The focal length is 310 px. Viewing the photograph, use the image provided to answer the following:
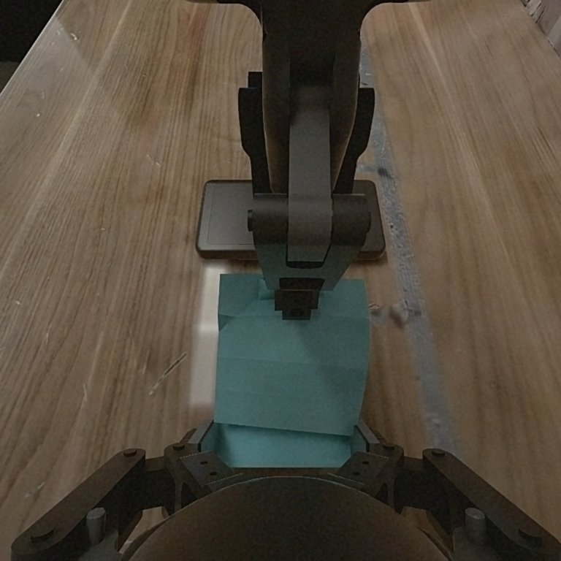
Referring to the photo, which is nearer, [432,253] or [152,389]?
[152,389]

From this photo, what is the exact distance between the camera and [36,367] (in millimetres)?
240

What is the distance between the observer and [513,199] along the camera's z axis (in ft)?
1.021

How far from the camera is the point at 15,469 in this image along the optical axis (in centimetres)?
21.0

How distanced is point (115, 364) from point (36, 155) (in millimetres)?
268

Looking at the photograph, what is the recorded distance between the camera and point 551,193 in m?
0.314

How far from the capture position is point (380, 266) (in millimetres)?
278

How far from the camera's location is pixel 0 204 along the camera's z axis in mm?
312

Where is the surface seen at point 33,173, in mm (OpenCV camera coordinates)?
(-264, -114, 331)

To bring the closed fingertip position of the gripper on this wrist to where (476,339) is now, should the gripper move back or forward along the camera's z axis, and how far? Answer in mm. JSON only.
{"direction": "forward", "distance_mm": 70}

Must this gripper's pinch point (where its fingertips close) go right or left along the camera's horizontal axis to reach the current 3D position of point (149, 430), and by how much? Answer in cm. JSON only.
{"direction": "left", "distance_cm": 9.5}

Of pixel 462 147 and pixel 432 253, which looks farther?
pixel 462 147

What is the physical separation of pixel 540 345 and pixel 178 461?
0.911 ft

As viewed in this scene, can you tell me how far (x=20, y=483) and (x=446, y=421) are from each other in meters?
0.295

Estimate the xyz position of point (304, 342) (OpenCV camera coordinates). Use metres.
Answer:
(0.012, 0.031, 0.156)

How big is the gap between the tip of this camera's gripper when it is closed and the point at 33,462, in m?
0.177

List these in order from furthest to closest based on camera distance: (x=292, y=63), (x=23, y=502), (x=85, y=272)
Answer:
(x=85, y=272)
(x=23, y=502)
(x=292, y=63)

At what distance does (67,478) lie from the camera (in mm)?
207

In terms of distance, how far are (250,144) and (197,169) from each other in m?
0.261

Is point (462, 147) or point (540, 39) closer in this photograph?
point (462, 147)

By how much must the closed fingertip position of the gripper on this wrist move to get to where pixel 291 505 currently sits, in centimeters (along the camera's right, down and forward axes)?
(0.0, -5.3, -12.8)

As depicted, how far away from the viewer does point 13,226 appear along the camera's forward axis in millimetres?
300

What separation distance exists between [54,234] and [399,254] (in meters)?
0.325

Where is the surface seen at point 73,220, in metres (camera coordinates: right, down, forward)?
(-0.202, -0.058, 0.302)

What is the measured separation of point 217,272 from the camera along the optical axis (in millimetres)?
276

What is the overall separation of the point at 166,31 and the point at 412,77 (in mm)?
359

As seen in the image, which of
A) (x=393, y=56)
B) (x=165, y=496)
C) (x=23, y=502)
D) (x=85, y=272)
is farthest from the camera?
(x=393, y=56)
